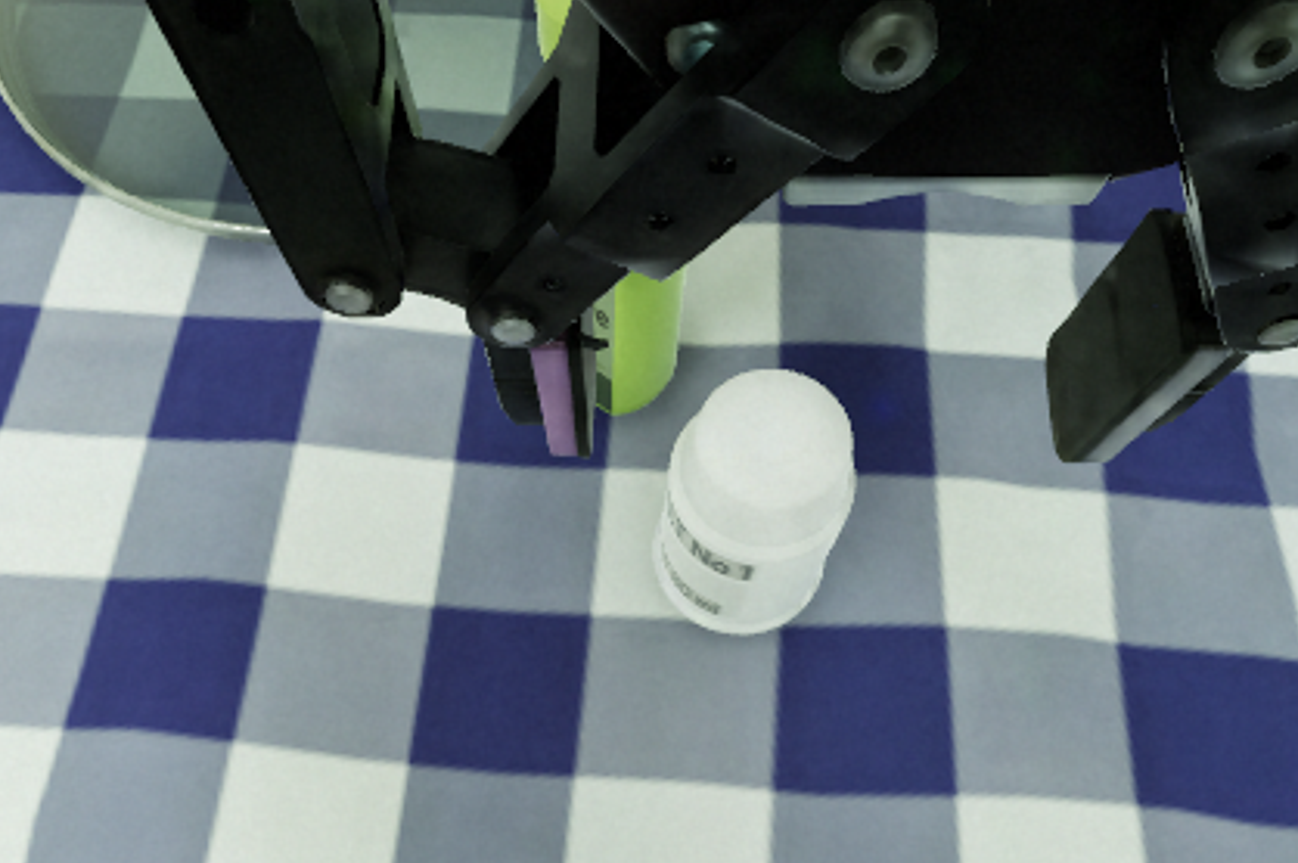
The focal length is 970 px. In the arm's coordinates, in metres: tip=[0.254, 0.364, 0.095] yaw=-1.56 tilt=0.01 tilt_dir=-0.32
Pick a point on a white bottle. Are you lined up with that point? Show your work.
White bottle: at (753, 538)
Going straight down, the gripper lands at: (792, 475)
Offset right in the picture: about -0.006 m
Offset up in the picture: about -0.007 m
Picture right, in the arm's axes = (cos(yaw), sin(yaw)) = (cos(-1.56), sin(-1.56)) = (0.011, -1.000)
Picture up, in the arm's axes = (-sin(yaw), cos(yaw)) = (1.000, 0.011)
Move = offset right * picture right + offset up * picture up = -0.006 * (0.011, -1.000) + (-0.007) * (1.000, 0.011) = (-0.007, 0.006) m
Target = tip + move = (0.254, 0.364) + (-0.007, 0.006) = (0.247, 0.370) m
Distance to move = sqrt((-0.007)^2 + 0.006^2) = 0.009 m
Lined up (within 0.02 m)? 0.009 < 0.02, so yes
